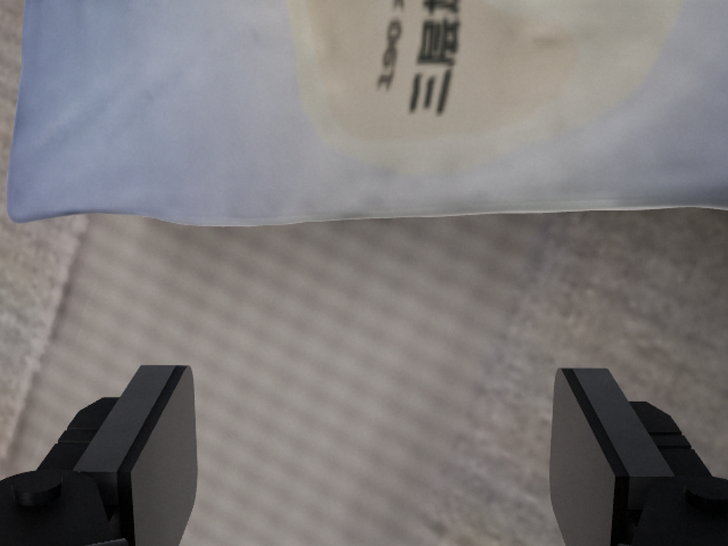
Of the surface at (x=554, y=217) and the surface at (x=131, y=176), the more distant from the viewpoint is the surface at (x=554, y=217).
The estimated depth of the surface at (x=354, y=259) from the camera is 30 cm.
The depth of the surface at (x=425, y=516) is 30 cm.
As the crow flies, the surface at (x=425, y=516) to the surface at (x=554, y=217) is 9 cm.
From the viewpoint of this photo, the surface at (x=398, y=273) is 29 cm away.
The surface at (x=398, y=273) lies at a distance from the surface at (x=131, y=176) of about 10 cm.
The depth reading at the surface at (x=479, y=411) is 29 cm.
